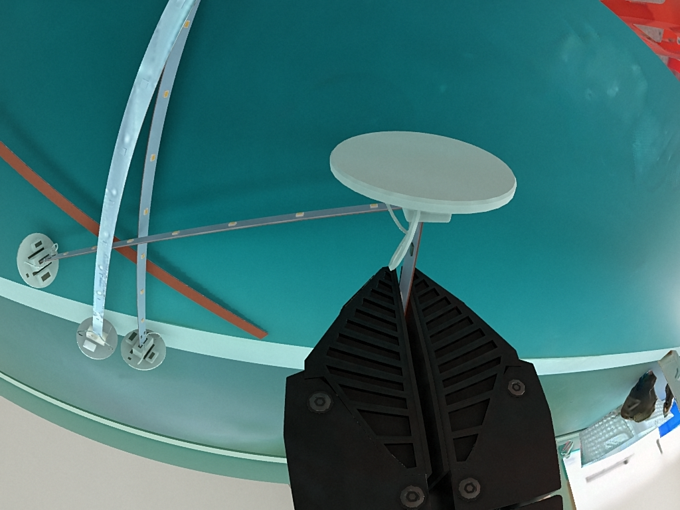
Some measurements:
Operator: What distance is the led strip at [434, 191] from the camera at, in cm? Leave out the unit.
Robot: 5.3
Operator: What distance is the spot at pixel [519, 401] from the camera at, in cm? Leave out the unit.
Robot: 6.0
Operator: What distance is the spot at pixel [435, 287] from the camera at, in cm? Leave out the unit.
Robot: 9.3
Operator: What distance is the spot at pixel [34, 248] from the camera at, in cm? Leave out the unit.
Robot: 16.1
